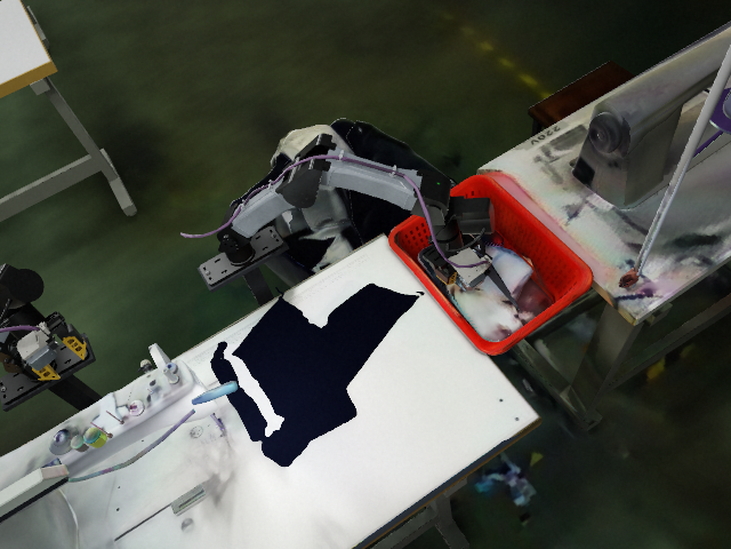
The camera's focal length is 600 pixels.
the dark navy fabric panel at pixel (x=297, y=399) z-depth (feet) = 4.1
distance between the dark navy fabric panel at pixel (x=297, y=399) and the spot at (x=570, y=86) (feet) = 4.9
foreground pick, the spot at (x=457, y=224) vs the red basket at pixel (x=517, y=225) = spot at (x=457, y=224)
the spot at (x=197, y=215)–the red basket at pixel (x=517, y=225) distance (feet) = 5.5
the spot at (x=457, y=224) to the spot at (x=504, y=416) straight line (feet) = 1.3
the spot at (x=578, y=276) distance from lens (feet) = 4.2
